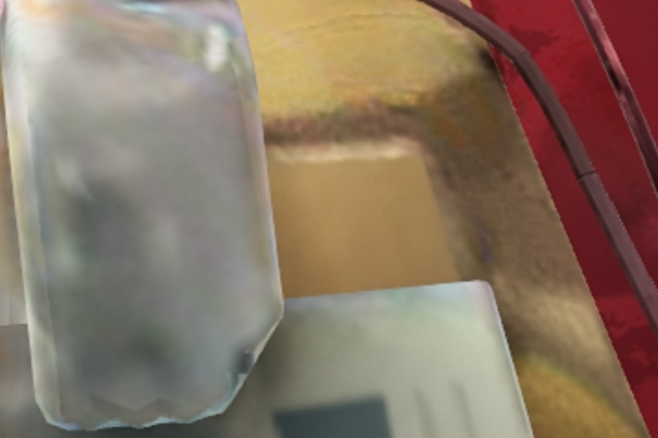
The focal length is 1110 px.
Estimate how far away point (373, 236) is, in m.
0.254
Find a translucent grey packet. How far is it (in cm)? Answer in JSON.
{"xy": [118, 100], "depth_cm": 17.1}
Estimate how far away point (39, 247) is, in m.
0.165
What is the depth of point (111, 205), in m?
0.163
